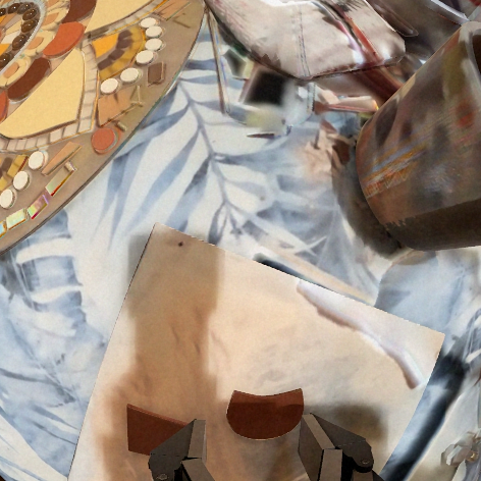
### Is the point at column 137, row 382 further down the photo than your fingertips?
No.

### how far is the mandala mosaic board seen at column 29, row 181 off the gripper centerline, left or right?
155mm to the left.

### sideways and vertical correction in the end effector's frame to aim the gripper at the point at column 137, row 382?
69mm to the left, 24mm up.

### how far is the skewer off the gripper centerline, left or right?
22mm to the left.

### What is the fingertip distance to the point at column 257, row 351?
Around 51mm.

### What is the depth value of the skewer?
Around 190mm.

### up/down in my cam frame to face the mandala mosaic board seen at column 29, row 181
Up.

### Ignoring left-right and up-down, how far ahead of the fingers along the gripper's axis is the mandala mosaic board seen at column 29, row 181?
Around 19mm.

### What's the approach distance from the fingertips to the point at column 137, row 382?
Around 20mm.

